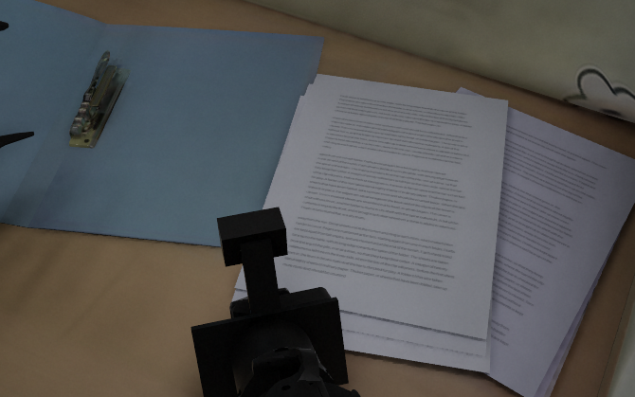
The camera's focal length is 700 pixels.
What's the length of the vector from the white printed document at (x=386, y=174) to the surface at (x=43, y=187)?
Estimated: 33.3 cm.
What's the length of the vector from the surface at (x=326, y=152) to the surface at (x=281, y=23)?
Estimated: 24.7 cm.
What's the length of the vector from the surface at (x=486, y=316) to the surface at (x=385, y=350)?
Estimated: 8.7 cm.
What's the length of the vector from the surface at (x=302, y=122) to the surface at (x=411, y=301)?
Estimated: 23.6 cm.
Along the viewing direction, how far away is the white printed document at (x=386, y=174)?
Around 66.9 cm.
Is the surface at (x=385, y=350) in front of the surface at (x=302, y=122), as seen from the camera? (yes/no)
yes
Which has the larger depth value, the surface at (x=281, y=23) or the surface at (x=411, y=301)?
Farther: the surface at (x=281, y=23)
